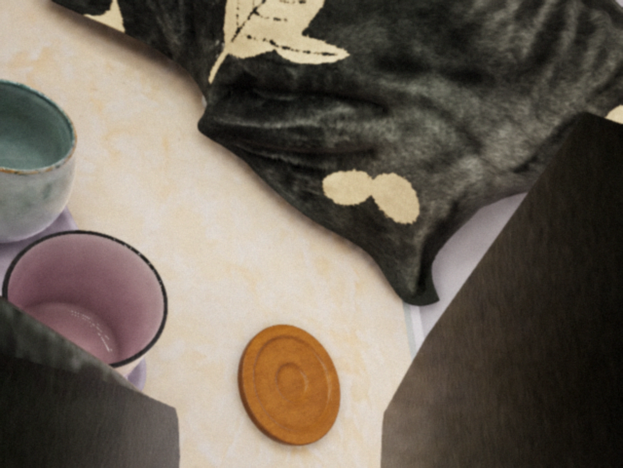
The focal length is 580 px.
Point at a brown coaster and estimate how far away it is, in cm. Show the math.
Position in the image: (289, 394)
Edges: (269, 326), (308, 444)
Size in the image = sqrt((308 - 269)^2 + (444 - 326)^2) = 124 px
True size ≈ 11.0 cm
Depth = focal length * true size / size in the image = 580 * 11.0 / 124 = 51.5 cm
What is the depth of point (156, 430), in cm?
7.0
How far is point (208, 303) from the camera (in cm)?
53.1
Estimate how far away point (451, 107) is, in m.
0.490
